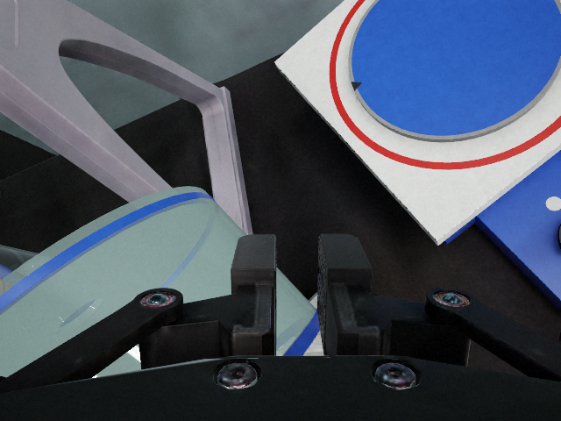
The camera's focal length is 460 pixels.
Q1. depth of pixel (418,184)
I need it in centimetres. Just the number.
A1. 23.6

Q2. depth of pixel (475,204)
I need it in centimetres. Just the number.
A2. 22.4

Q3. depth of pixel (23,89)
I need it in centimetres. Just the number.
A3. 19.0

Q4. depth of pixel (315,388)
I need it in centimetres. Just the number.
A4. 4.4

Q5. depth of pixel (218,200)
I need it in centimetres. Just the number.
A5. 37.4

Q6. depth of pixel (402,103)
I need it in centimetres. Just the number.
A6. 24.8

